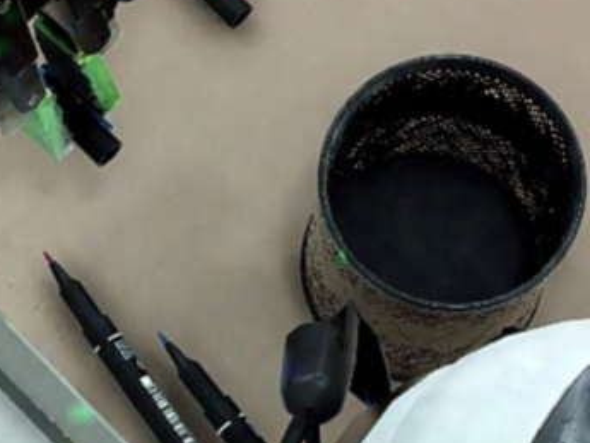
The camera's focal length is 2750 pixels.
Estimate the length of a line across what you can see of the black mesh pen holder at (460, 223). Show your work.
Real size ≈ 7.9 cm
Edge pixels: (319, 155), (550, 276)
Size in the image = √((550 - 319)² + (276 - 155)²) = 261 px
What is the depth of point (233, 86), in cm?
95.3
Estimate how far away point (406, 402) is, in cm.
64.5
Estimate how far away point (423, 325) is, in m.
0.859
